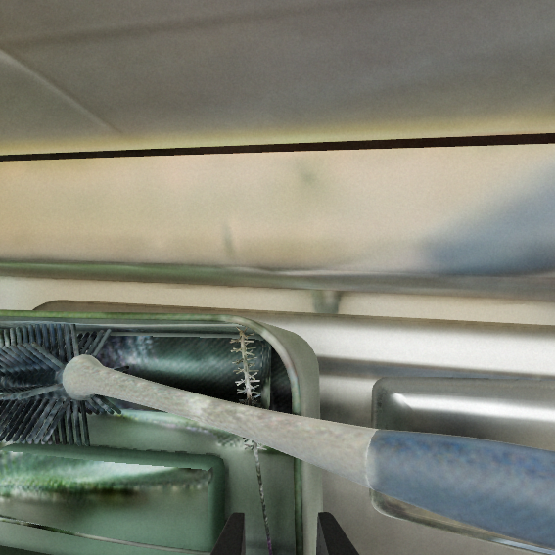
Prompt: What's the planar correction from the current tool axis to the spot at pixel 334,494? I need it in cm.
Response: Right: 2.6 centimeters, down: 5.9 centimeters.

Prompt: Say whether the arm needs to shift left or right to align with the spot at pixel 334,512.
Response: Right.

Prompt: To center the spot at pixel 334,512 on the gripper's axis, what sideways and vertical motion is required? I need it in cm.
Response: Right: 2.6 centimeters, down: 6.6 centimeters.

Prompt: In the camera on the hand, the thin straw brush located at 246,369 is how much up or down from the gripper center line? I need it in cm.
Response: Up: 1.7 centimeters.

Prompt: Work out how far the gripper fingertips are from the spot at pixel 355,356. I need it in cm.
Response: ~9.9 centimeters.

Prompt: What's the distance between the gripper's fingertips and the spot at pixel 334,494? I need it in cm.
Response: ~9.9 centimeters.

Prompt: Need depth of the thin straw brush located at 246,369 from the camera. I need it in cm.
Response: ~15.1 centimeters.

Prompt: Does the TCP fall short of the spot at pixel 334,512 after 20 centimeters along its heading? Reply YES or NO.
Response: NO.

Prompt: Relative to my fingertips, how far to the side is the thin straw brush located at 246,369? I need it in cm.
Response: Left: 1.0 centimeters.

